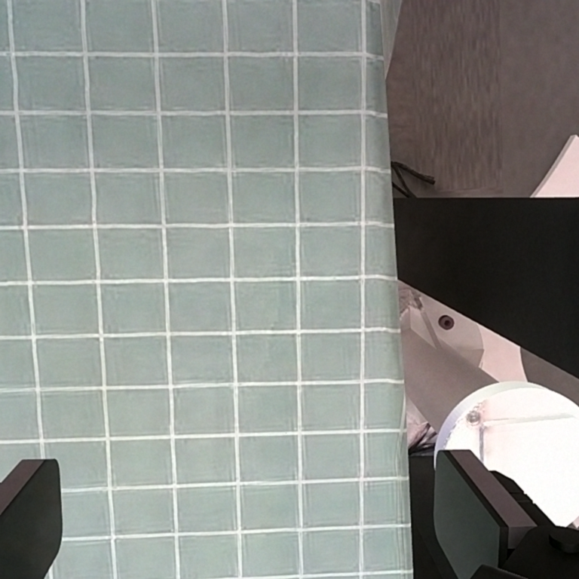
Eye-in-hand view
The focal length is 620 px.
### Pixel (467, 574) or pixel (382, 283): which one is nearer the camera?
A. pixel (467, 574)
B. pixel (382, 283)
A.

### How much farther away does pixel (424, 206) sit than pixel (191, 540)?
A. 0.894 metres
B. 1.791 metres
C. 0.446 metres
C.

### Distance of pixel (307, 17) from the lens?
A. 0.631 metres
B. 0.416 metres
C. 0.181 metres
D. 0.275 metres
B.

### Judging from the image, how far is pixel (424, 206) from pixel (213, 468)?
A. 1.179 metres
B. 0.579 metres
B.

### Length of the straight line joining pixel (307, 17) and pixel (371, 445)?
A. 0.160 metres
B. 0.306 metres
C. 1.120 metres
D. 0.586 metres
B.

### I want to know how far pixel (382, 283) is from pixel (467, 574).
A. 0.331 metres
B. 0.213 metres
A.

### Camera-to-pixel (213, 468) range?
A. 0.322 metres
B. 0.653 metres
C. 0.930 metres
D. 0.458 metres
D.

